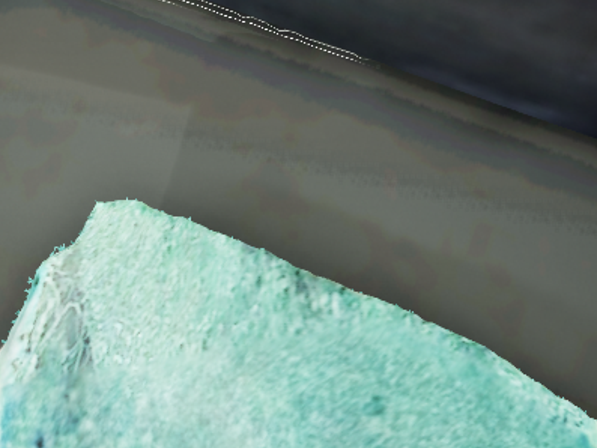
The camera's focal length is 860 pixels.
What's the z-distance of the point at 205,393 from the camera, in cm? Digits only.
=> 9.4
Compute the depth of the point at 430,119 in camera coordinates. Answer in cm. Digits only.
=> 13.1
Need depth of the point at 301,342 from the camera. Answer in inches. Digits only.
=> 3.8
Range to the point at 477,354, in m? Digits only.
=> 0.096
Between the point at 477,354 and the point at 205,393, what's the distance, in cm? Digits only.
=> 3.0
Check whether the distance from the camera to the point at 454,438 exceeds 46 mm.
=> yes
